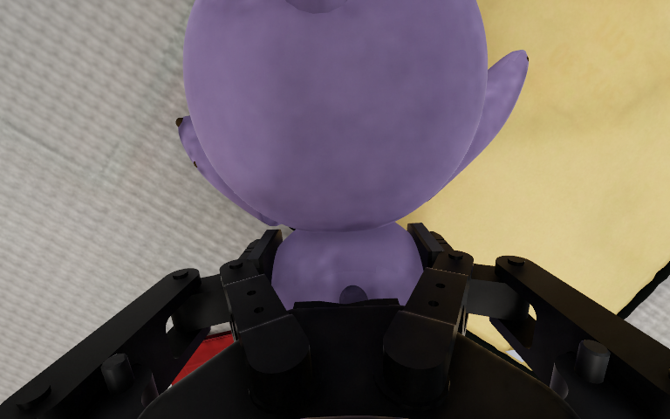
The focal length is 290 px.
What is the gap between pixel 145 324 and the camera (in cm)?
7.8

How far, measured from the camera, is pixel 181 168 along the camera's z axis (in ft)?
0.647

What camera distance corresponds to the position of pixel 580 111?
186 millimetres

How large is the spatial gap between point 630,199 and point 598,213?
0.023 metres

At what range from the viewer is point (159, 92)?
7.30 inches

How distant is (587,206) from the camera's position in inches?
7.91

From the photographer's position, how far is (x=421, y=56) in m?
0.085

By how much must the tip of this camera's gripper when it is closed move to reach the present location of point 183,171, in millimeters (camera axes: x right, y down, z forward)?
(-109, -44, 46)

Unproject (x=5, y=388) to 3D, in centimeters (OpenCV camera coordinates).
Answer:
(-27.2, 14.7, 23.7)

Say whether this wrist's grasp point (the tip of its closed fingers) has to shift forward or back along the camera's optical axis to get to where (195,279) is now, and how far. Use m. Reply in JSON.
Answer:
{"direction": "back", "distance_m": 0.050}

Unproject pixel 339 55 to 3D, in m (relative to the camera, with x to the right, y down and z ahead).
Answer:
(0.001, -0.044, 0.082)

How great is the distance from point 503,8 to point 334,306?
0.660 feet

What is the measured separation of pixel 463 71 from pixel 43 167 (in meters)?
0.262

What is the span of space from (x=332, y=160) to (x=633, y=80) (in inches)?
8.67

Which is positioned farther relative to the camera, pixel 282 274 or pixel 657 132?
pixel 657 132

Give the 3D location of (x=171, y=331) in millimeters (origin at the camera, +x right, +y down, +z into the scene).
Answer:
(-59, 44, 104)

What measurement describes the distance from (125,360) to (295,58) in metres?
0.088

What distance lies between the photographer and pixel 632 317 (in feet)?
0.757

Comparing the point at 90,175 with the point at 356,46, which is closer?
the point at 356,46

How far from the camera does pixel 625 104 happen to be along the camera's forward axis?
0.185 meters

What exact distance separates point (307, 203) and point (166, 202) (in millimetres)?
146

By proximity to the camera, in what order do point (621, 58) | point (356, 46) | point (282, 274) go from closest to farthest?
point (356, 46) → point (282, 274) → point (621, 58)

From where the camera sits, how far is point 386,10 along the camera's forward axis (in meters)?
0.081

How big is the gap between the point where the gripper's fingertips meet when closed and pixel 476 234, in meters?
0.111

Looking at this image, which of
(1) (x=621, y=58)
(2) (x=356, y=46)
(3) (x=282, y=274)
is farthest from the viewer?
(1) (x=621, y=58)

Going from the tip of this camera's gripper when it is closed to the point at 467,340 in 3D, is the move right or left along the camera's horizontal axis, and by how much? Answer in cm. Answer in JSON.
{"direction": "right", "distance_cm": 2.6}

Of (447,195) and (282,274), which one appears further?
(447,195)
